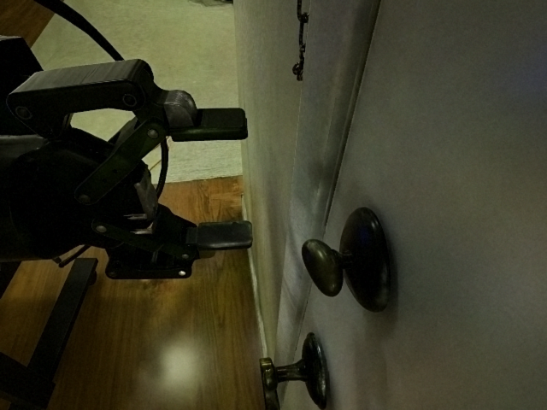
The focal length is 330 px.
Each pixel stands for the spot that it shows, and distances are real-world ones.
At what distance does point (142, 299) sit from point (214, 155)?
0.904 m

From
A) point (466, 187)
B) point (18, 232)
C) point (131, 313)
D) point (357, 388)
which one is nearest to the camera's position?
point (466, 187)

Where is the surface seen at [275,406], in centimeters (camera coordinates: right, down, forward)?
(0.2, 18.7, 31.1)

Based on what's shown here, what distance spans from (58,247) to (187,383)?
3.712 feet

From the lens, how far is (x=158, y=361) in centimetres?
119.2

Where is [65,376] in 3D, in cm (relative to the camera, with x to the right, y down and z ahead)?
(-71.8, 59.1, 115.2)

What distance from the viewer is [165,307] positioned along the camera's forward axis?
4.346ft

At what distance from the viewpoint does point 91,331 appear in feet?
4.115

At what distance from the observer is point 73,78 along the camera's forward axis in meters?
0.150

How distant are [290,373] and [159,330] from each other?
109.7 cm

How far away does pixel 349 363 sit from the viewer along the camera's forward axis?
0.781 ft

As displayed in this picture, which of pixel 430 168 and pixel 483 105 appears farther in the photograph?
pixel 430 168

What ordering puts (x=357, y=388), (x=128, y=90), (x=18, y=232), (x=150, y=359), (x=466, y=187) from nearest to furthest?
1. (x=466, y=187)
2. (x=128, y=90)
3. (x=18, y=232)
4. (x=357, y=388)
5. (x=150, y=359)

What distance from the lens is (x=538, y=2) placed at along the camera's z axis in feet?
0.245

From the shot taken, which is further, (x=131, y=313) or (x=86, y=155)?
(x=131, y=313)

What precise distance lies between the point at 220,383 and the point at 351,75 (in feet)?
3.980

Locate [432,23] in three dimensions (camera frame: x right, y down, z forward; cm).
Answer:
(5.3, -6.0, 11.1)

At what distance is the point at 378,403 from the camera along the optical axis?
192 millimetres

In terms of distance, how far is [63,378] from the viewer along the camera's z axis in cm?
114.6

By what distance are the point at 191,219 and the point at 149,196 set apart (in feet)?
4.777

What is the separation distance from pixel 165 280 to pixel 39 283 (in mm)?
512

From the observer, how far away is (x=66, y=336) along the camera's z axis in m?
1.143

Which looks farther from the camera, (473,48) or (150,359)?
(150,359)
